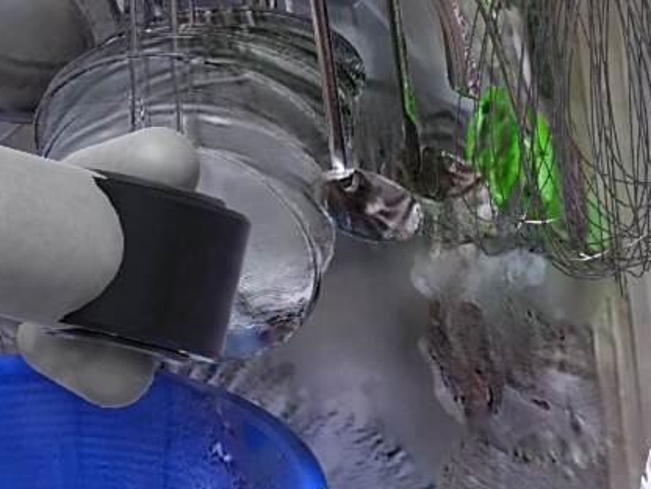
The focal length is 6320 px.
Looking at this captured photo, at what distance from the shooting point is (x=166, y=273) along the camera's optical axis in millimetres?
2603

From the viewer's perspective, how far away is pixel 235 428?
3194 millimetres

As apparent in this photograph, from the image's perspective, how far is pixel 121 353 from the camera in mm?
2626

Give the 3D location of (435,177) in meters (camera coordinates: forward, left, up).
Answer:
(3.048, -0.053, 0.032)

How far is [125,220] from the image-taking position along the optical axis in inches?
102.46

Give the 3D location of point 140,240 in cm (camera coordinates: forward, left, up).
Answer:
(260.2, 7.6, 0.2)

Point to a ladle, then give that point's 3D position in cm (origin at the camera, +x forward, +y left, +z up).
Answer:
(374, 195), at (297.4, -2.3, 2.3)

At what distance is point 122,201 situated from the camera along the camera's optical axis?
8.542ft

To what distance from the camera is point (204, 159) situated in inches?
117.49

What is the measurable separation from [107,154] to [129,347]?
0.093m

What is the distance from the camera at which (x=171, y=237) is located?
2.604 metres

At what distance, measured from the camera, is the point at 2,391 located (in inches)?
128.07
